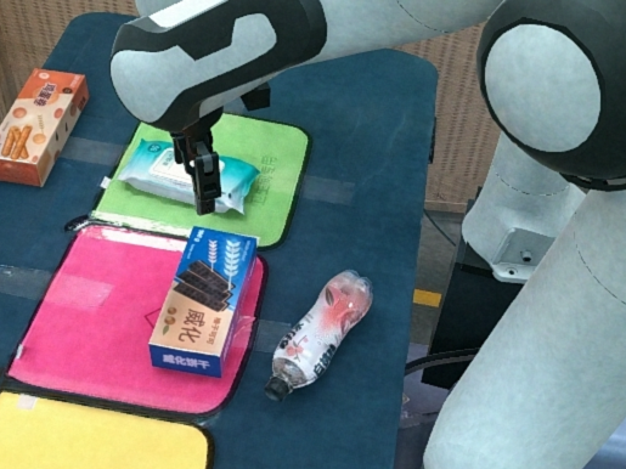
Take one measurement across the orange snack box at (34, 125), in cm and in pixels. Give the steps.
Real size ~ 9.8 cm
Edges: (8, 112), (65, 142)
Size in the image = sqrt((65 - 8)**2 + (142 - 112)**2) = 64 px
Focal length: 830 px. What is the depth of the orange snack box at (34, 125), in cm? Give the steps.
Depth = focal length * real size / size in the image = 830 * 9.8 / 64 = 127.1 cm
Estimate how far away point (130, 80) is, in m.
0.68
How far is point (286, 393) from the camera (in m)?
1.01
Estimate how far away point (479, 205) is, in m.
1.20
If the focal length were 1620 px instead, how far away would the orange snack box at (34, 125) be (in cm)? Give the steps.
Depth = focal length * real size / size in the image = 1620 * 9.8 / 64 = 248.1 cm
